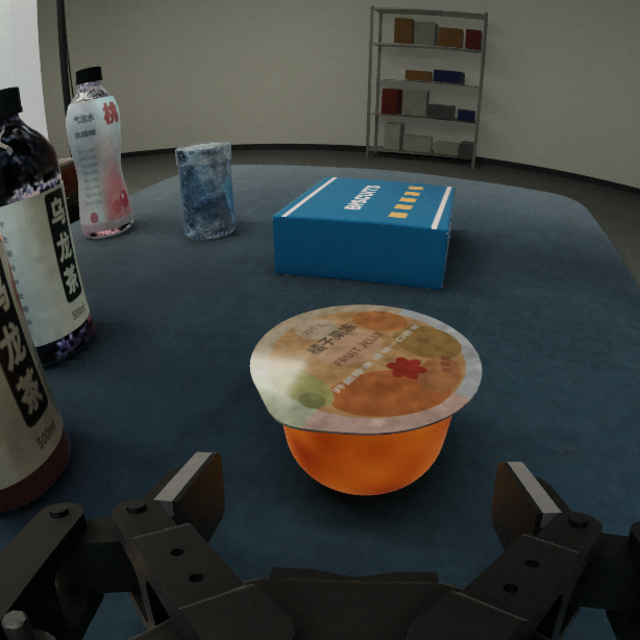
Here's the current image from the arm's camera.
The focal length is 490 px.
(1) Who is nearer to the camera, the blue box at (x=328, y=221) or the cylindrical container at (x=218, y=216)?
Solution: The blue box
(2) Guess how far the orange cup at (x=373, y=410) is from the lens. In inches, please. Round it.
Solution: 6 in
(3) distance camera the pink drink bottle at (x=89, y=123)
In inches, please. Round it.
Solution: 19 in
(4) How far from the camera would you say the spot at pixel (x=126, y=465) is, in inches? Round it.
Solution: 8 in
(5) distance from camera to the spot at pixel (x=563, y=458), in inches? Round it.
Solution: 8 in
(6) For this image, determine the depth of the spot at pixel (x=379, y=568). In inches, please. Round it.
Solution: 6 in
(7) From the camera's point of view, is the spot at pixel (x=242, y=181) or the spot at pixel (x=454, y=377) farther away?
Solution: The spot at pixel (x=242, y=181)
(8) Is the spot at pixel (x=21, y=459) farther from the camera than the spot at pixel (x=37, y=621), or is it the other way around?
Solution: The spot at pixel (x=21, y=459)
